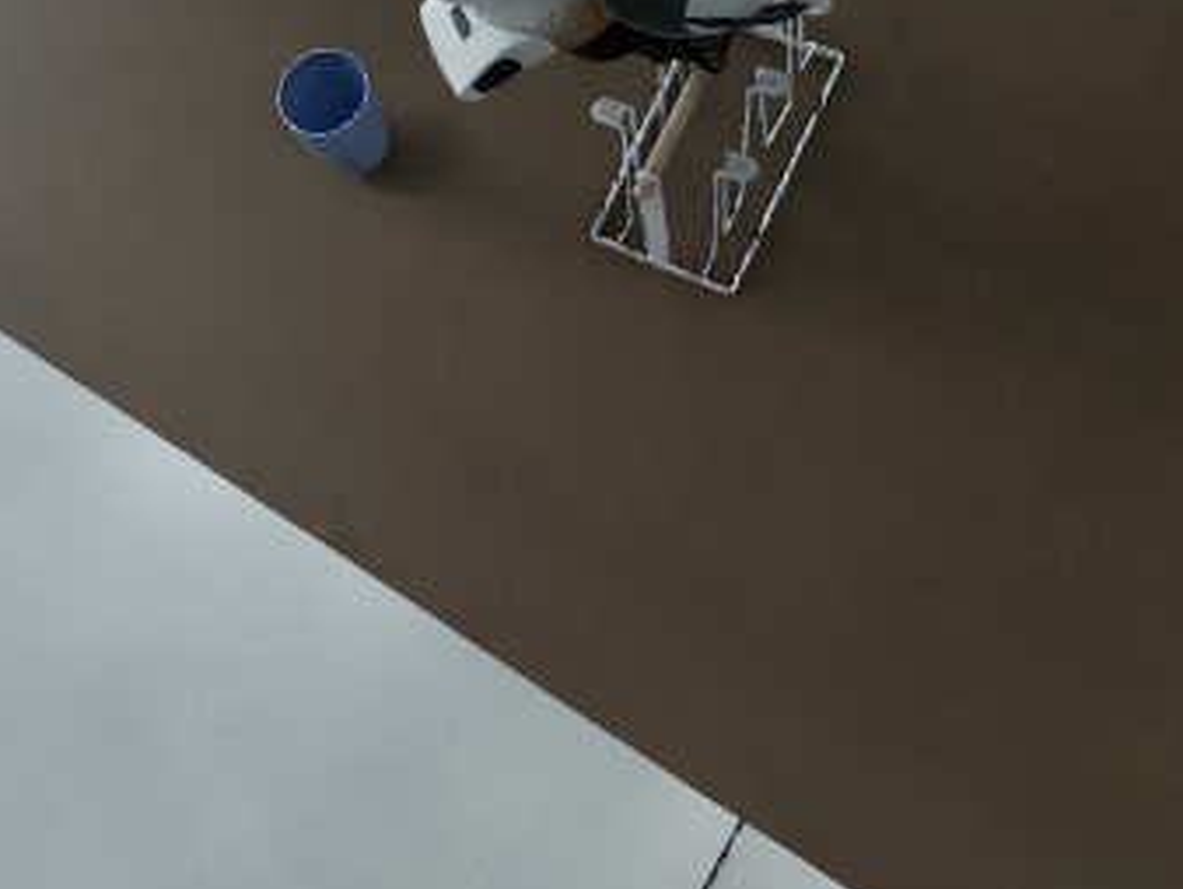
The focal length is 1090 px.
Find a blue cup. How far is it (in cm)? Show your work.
Position in the image: (351, 138)
Edge pixels: (294, 63), (384, 153)
Size in pixels = sqrt((384 - 294)^2 + (153 - 63)^2) = 127 px
Physical size ≈ 10.7 cm
Depth = focal length * physical size / size in pixels = 1090 * 10.7 / 127 = 91.8 cm
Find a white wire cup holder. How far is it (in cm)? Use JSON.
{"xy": [677, 120], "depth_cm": 76.1}
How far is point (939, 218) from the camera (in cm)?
89.2
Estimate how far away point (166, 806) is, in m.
0.903
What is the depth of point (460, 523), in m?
0.908
